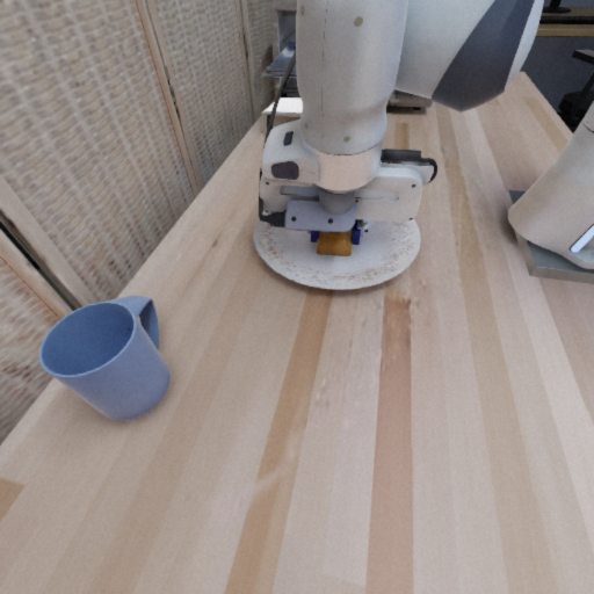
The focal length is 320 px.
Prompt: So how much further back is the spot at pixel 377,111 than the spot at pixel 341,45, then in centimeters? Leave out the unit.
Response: 5.3

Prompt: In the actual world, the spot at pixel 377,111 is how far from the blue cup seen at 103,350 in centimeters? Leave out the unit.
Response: 36.2

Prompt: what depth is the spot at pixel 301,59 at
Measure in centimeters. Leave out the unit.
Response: 25.7

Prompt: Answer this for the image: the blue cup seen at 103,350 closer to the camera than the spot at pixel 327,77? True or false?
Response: False

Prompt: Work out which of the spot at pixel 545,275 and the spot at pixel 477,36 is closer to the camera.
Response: spot at pixel 477,36

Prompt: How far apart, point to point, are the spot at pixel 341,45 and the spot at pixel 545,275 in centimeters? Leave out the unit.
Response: 40.5

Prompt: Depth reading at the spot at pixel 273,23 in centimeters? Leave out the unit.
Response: 77.7

